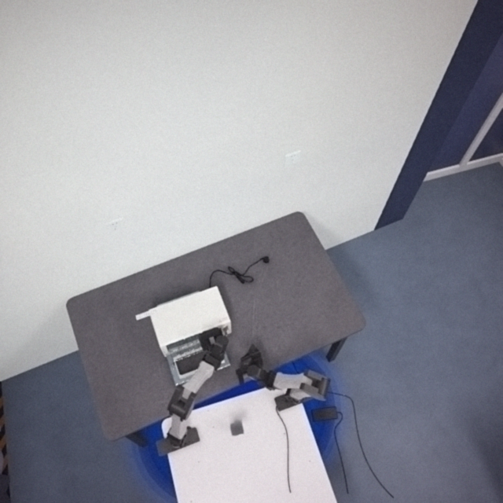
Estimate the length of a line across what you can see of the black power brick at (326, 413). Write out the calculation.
Physical size ≈ 15.9 cm
Endpoints: (312, 415), (337, 412)
Apparent size = √((337 - 312)² + (415 - 412)²) = 25 px
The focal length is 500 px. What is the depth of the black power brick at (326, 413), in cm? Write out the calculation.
Distance = focal length · physical size / apparent size = 500 · 15.9 / 25 = 318.0 cm
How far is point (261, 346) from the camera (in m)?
2.585
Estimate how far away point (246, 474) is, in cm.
229.9
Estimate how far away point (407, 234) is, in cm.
378.2
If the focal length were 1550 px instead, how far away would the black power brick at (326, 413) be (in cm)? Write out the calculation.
Distance = focal length · physical size / apparent size = 1550 · 15.9 / 25 = 985.8 cm
